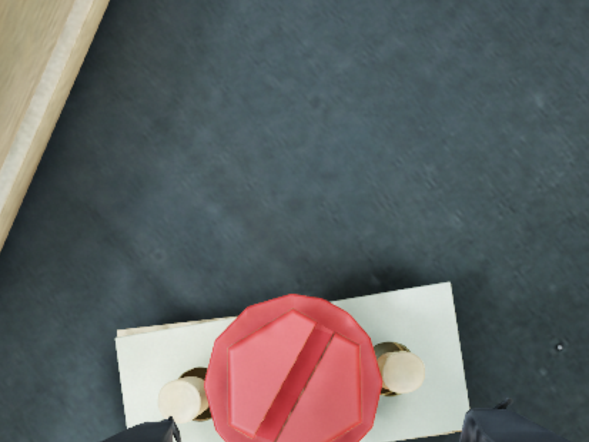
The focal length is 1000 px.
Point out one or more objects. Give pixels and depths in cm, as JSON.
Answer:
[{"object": "toy screw", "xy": [310, 381], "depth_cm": 17.8}]

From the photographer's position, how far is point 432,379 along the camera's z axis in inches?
8.12

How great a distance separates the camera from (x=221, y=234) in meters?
0.229

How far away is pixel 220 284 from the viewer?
227mm

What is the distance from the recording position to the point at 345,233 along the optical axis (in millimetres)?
230

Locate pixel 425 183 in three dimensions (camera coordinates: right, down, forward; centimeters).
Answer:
(3.0, -0.9, 23.1)

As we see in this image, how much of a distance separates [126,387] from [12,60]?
0.070 metres

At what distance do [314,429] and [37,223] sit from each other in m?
0.089

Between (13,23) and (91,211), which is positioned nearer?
(13,23)

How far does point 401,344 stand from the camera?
207 mm

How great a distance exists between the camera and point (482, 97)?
0.235 metres

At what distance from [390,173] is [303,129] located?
2.3cm

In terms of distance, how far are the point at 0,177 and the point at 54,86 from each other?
0.023m

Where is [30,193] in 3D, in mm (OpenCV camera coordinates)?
(-61, -6, 230)

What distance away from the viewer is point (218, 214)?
0.753ft

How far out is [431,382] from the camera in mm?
206
